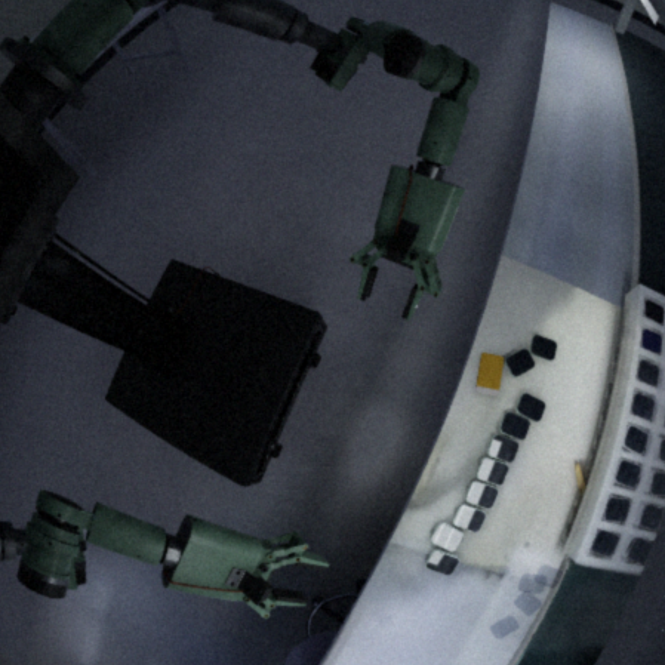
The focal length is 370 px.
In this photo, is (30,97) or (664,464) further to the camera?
(664,464)

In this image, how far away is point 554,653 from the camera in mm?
365

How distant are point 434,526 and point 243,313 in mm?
791

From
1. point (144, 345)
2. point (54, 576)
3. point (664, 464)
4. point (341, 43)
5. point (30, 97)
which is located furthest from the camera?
point (144, 345)

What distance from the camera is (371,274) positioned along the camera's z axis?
1.684 ft

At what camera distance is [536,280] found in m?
0.580

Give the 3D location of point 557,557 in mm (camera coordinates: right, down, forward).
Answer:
(360, 369, 438)

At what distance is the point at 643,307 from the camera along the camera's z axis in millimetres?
453

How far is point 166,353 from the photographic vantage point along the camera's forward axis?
1.049 metres

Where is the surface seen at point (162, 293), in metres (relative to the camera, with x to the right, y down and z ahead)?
(-0.569, -0.128, 1.132)

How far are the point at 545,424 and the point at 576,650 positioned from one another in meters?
0.438

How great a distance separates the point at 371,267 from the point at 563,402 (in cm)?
38.5

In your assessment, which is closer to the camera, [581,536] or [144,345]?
[581,536]

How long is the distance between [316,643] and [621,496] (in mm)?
785

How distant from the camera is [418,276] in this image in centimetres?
47.8

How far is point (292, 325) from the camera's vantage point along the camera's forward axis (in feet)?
3.379

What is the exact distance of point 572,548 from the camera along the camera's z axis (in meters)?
0.394
